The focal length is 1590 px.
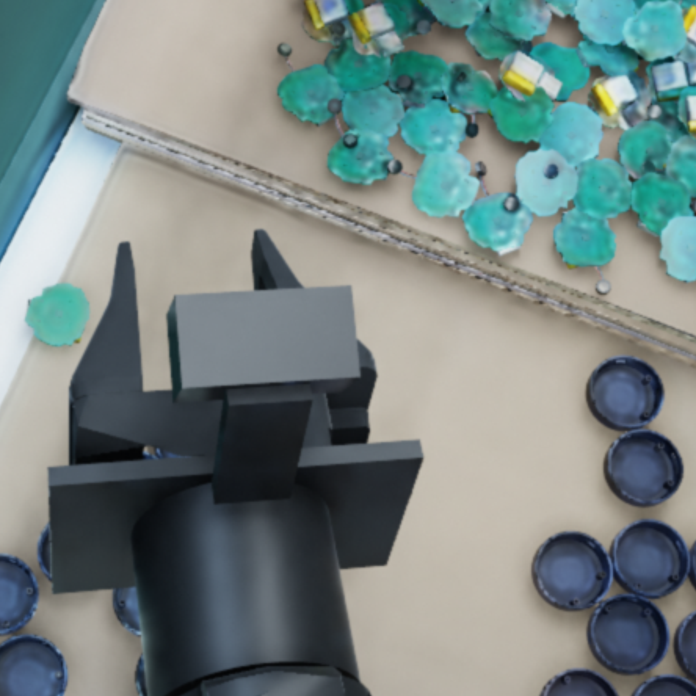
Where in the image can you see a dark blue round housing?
(30,668)

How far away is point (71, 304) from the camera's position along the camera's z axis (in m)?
0.623

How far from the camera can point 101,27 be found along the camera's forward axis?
2.105 ft

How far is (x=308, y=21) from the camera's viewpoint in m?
0.652

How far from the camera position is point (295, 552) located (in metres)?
0.422

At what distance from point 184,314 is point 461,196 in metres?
0.280

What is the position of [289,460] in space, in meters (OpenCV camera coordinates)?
(-0.015, 0.028, 0.395)

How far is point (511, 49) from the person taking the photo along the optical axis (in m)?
0.652

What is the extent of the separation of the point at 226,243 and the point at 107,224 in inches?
1.93

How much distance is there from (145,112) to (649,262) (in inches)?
8.27

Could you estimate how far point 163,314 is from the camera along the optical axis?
24.82 inches

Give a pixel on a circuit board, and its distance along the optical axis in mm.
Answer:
(55, 306), 621 mm

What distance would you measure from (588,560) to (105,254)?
225mm

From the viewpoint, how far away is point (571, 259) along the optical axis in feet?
2.062

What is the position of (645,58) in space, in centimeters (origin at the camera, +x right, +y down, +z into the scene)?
(12.0, -11.7, 65.2)

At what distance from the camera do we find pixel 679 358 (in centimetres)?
64.8
